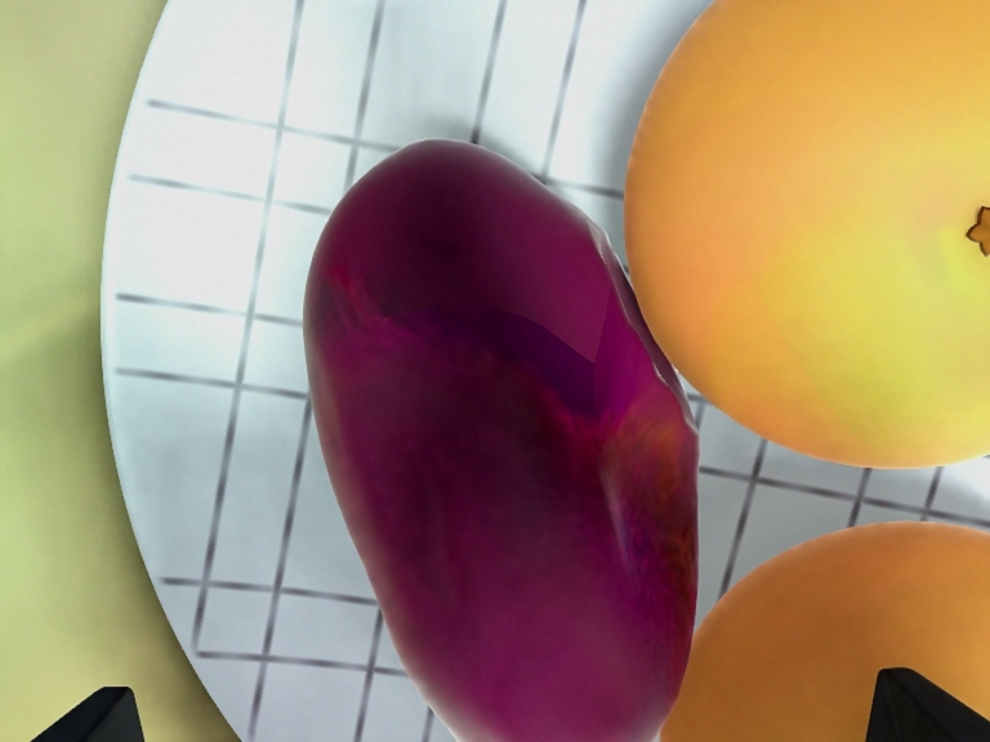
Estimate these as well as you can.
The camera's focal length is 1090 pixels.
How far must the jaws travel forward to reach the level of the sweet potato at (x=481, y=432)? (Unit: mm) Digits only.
37

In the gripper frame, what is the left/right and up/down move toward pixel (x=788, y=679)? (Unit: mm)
right by 40, down by 26

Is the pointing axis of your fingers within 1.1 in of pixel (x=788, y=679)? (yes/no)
no

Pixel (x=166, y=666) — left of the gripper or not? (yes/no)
yes

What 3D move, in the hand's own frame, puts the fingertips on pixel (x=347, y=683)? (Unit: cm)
left by 2.7, down by 6.2, forward by 7.3

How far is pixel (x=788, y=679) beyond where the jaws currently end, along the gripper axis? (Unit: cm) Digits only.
3.4

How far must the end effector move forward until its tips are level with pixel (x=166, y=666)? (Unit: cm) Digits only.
7.8

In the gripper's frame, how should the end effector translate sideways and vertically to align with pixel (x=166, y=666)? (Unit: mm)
left by 62, down by 63

